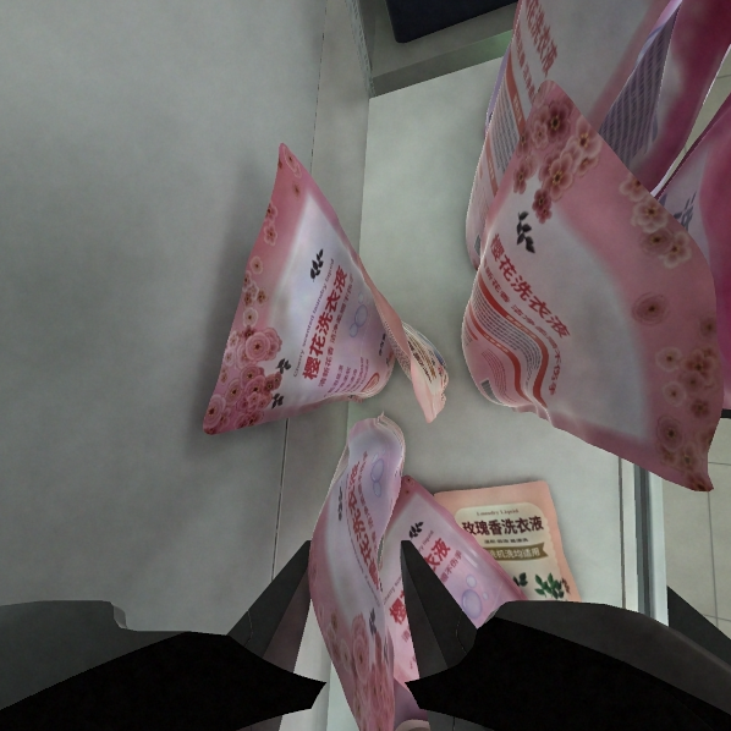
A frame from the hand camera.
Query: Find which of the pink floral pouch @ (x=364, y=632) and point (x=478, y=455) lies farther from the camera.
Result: point (x=478, y=455)
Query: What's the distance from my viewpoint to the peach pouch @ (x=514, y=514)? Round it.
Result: 24 cm
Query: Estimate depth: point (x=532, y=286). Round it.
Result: 12 cm
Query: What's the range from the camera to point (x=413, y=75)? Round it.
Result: 36 cm
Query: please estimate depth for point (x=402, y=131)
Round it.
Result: 34 cm
